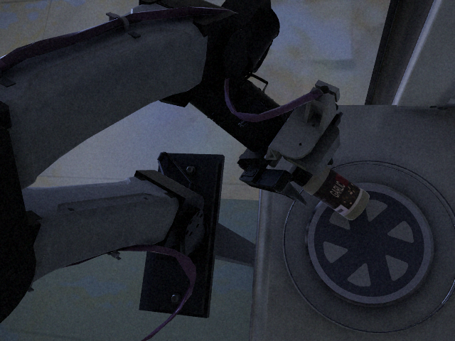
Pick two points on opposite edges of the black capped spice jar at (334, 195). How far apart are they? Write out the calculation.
True span: about 3.9 cm
Opposite edges: (328, 206), (346, 179)
Apparent span = sqrt((346 - 328)^2 + (206 - 179)^2) = 32 px
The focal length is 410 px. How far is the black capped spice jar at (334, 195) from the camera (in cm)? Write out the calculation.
Depth = focal length * true span / apparent span = 410 * 3.9 / 32 = 50.0 cm
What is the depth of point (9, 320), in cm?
147.5
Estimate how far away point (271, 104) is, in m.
0.42
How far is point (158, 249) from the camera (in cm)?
40.8
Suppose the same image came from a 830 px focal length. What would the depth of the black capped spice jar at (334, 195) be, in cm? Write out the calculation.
Depth = focal length * true span / apparent span = 830 * 3.9 / 32 = 101.2 cm
